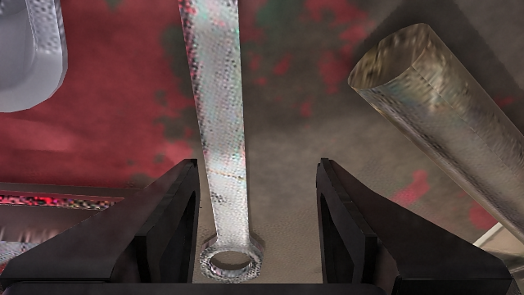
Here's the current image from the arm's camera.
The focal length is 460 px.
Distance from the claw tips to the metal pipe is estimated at 9.3 centimetres.
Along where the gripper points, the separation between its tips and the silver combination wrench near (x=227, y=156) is 7.5 centimetres.
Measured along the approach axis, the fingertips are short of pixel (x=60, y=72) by 2.8 centimetres.
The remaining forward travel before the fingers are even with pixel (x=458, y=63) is 5.6 centimetres.
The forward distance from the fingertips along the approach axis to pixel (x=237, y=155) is 7.5 centimetres.
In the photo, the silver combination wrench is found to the left of the gripper.
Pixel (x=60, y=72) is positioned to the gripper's left.
